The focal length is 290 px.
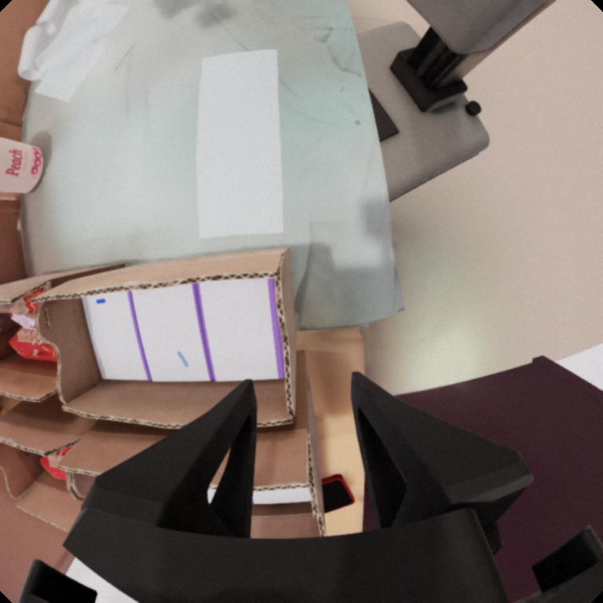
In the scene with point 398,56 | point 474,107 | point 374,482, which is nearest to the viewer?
point 374,482

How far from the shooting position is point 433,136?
596 millimetres

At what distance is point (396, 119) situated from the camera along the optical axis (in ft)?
1.931

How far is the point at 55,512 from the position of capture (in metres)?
0.187

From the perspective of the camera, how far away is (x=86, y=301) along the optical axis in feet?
0.706

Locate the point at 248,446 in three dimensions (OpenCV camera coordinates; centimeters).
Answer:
(-1.9, 5.2, 9.3)

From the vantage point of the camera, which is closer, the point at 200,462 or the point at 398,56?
the point at 200,462

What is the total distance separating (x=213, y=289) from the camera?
21.4 cm

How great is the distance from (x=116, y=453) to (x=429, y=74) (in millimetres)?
814

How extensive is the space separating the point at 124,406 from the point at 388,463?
0.204 meters

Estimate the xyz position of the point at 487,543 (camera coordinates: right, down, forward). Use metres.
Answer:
(0.028, 0.036, 0.026)

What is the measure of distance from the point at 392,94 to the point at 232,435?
79.0cm

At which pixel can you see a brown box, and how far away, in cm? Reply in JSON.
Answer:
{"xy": [201, 396], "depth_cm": 21.1}

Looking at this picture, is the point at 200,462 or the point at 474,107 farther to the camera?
the point at 474,107

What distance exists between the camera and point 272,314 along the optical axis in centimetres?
21.9

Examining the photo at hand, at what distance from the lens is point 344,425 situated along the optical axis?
0.354 meters

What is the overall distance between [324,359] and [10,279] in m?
0.516

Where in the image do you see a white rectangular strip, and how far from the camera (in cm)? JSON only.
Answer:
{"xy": [253, 155], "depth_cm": 31.2}

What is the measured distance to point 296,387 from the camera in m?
0.244
